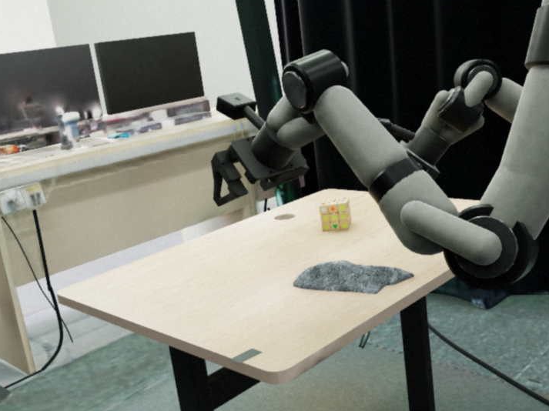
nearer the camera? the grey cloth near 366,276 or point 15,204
the grey cloth near 366,276

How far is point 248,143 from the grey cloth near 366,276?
313 mm

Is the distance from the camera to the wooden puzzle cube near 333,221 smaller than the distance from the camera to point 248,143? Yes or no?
no

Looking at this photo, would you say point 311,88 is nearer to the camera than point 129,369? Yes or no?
yes

